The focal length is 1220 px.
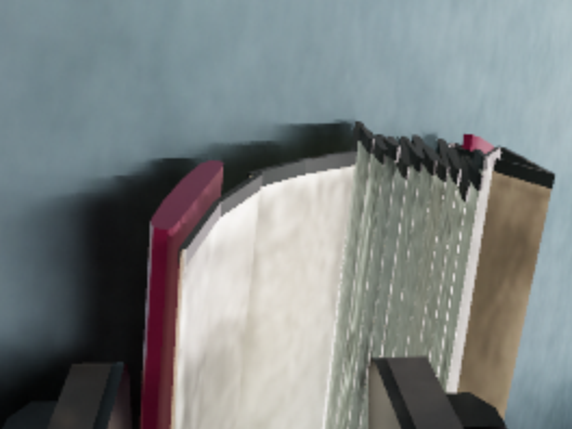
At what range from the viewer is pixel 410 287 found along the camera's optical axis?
19.4cm

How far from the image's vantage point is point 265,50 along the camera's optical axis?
188mm

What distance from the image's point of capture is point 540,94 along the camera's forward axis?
31.4 centimetres

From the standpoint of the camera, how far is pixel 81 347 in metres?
0.159

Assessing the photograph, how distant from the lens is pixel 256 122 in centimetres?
19.0

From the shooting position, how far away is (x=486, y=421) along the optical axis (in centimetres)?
14.3

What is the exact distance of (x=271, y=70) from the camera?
0.627ft

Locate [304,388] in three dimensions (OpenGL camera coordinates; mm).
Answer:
(3, -27, -189)

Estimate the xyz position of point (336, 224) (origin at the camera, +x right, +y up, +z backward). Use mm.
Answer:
(8, -1, -187)

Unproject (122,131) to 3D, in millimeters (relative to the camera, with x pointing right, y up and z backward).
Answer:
(-21, 11, -159)

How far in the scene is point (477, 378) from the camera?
7.97 inches

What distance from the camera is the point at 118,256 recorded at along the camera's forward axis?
6.41 inches
